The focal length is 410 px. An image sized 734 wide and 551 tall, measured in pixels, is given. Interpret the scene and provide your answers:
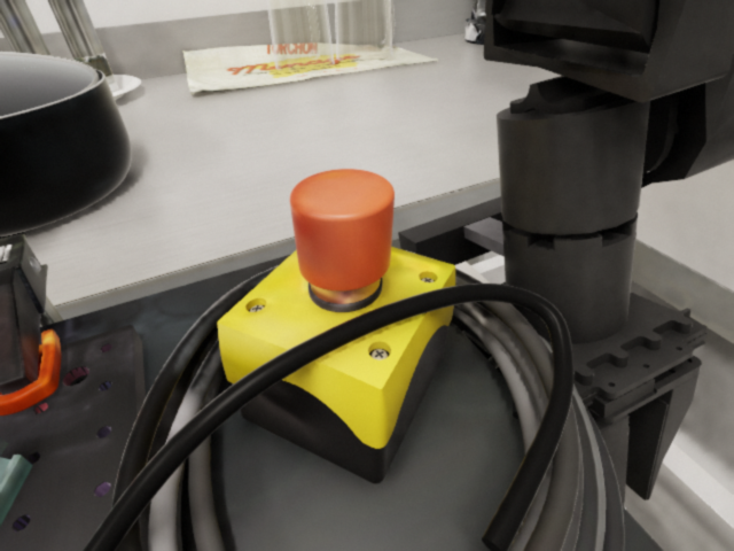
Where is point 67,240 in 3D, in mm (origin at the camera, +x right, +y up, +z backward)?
(-281, 33, -382)

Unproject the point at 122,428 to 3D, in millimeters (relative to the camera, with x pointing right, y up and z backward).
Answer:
(-101, -63, -168)

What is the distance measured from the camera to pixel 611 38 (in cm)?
12.6

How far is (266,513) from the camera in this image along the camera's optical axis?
0.502ft

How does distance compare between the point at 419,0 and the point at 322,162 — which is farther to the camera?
the point at 419,0

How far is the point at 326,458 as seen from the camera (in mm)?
166

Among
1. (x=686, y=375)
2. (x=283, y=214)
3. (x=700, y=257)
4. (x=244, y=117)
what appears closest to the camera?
(x=686, y=375)

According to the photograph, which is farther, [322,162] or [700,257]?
[322,162]

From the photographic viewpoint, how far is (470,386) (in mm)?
194

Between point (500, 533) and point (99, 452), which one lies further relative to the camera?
point (99, 452)

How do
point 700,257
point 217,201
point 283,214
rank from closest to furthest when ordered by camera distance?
point 700,257
point 283,214
point 217,201

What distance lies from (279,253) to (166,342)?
16.2 centimetres

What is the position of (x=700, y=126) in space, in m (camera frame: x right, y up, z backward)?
(0.135, 0.060, -0.165)

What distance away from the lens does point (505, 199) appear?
185mm

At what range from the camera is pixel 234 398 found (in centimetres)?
11.8

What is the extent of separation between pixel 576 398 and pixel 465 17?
124.1cm

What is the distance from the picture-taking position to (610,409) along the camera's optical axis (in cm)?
17.4

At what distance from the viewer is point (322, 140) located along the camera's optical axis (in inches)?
21.75

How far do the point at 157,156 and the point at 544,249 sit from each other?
52.2cm

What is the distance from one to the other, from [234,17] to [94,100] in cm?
64.2

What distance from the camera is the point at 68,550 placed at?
0.441ft

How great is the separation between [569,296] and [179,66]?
1.01 meters

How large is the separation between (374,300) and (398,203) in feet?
0.88
